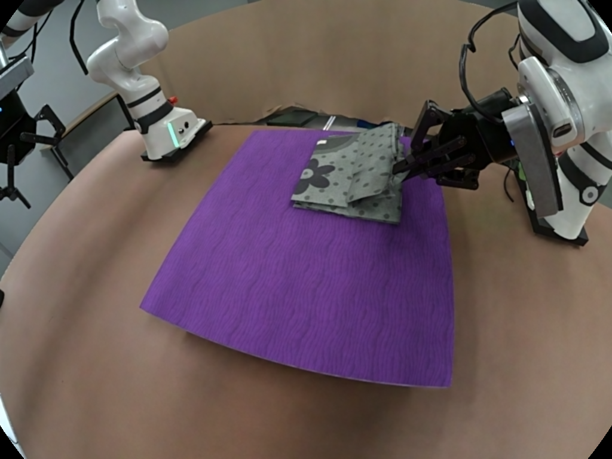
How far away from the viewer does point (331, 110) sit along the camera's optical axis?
1.92m

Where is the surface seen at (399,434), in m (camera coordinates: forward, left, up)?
(0.224, -0.117, -0.256)

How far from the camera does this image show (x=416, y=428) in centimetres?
22.4

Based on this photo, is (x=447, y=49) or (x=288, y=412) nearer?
(x=288, y=412)

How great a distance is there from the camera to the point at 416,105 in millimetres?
1631

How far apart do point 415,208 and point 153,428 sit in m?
0.53

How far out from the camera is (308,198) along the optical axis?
36.7cm

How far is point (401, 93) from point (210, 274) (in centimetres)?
189.5

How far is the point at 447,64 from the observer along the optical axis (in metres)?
1.28

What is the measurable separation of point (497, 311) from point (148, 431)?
572 millimetres

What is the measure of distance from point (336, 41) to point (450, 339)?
6.265 feet

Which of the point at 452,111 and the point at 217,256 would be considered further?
the point at 217,256

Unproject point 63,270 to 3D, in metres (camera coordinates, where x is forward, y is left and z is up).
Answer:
(0.462, 0.680, -0.115)

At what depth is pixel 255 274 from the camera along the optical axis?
315 millimetres

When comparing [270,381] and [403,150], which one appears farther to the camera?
[403,150]

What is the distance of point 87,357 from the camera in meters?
0.31

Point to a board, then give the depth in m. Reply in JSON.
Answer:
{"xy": [319, 271], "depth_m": 0.307}

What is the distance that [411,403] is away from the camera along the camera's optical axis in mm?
248
